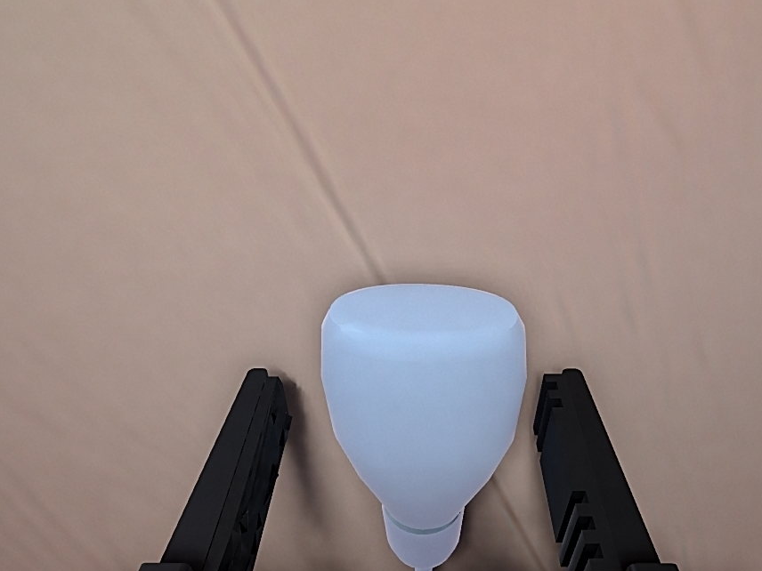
How far should the jaws open to grab the white glue bottle at x=444, y=383? (in inches) Number only.
Answer: 1.4
